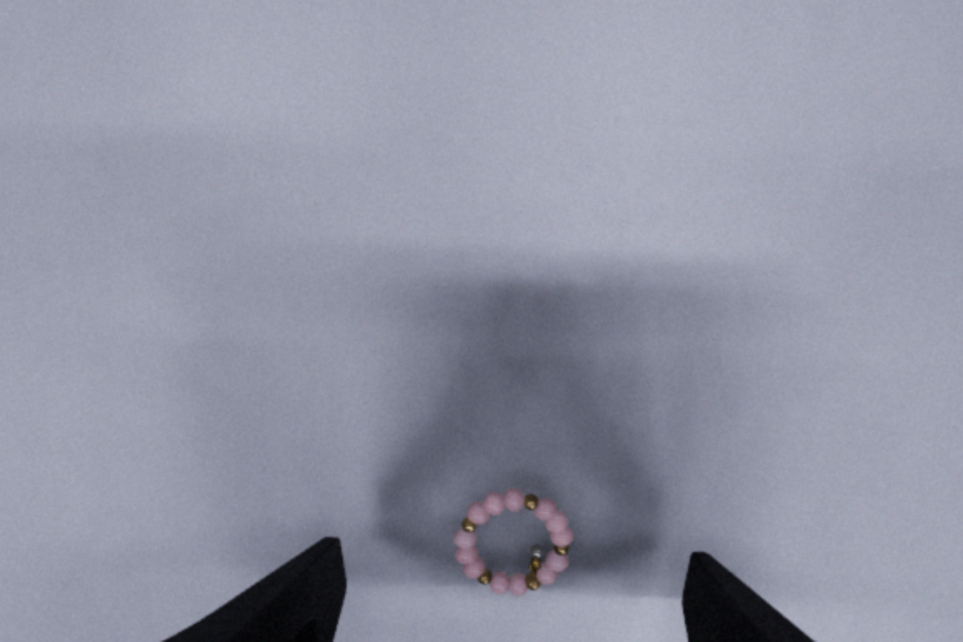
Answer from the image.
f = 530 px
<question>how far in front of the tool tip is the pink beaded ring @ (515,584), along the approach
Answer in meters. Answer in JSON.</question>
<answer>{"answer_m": 0.006}</answer>
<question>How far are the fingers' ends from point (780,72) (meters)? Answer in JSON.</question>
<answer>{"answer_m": 0.101}</answer>
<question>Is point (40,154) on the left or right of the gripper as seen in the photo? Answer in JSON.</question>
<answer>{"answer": "left"}</answer>
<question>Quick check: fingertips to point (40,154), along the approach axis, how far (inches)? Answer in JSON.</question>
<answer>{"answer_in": 0.7}</answer>
